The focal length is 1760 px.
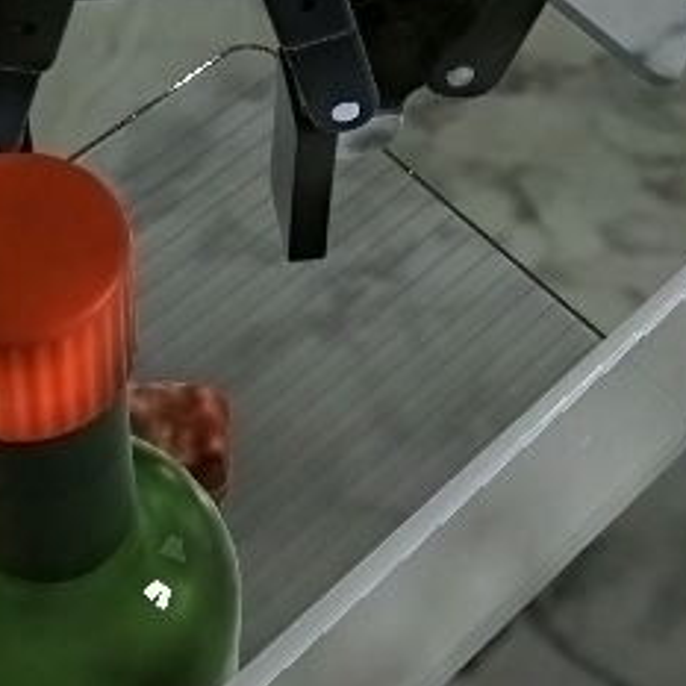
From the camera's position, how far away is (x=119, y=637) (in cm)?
24.0

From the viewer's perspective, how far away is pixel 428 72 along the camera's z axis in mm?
281

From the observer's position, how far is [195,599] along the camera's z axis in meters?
0.248

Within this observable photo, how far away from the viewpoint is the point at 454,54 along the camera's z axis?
278 millimetres

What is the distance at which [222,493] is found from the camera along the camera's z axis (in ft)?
1.159

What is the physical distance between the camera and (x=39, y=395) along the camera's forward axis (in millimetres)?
186
